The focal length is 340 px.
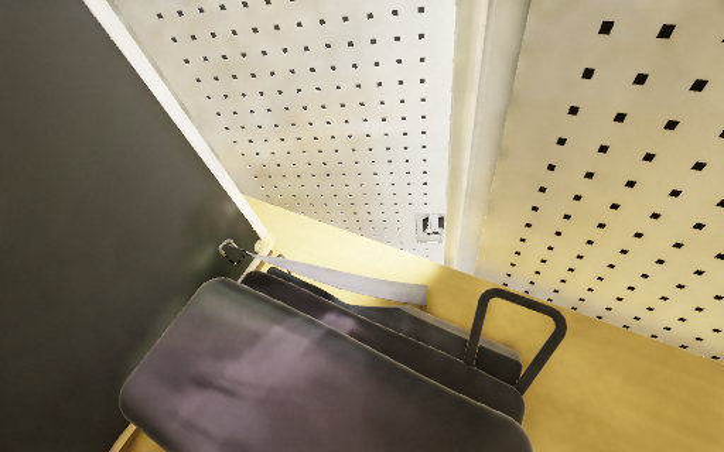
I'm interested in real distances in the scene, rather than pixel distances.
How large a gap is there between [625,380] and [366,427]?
15.68 inches

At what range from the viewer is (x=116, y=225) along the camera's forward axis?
415 mm

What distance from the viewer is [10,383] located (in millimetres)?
369

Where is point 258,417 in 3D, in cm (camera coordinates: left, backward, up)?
(11.2, -36.9, -20.6)

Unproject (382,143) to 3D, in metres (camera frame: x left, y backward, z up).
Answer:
(-0.043, -0.722, 0.174)

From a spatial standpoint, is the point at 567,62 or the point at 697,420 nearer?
the point at 567,62

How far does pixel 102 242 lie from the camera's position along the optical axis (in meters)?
0.41

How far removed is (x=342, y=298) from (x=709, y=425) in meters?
0.54

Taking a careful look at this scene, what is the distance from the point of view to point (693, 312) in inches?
18.16

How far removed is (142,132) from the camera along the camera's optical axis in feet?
1.33

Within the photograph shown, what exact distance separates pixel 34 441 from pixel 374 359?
0.42m

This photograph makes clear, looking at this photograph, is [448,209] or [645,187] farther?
[448,209]

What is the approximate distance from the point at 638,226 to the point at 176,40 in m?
0.75

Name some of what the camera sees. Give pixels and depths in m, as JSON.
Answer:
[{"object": "dark case", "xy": [299, 376], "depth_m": 0.386}]

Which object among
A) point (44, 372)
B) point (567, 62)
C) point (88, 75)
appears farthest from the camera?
point (44, 372)

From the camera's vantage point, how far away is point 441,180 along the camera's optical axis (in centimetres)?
79.2

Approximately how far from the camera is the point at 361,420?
351 mm

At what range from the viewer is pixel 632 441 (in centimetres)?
45.0
